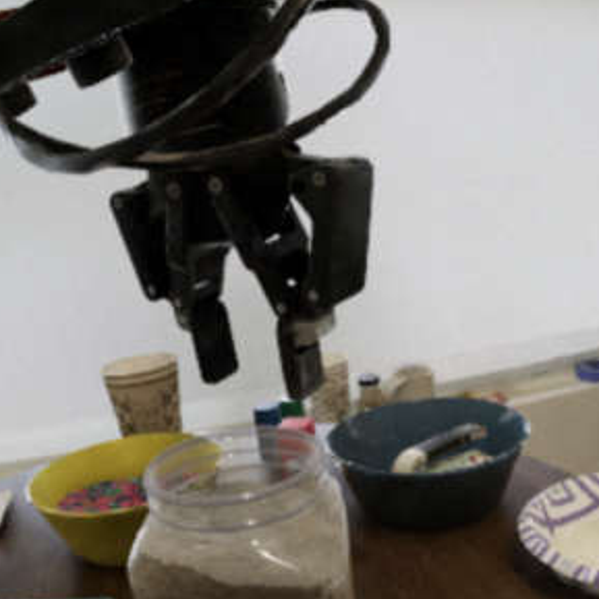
Give the depth of the rice jar at (197, 562) relative to the camera.
Around 25.2 cm.

Give the depth of pixel (332, 162) relative to the camera.
Around 23.9 cm.

Give the depth of pixel (568, 593) relative to the camera.
Around 37.1 cm.

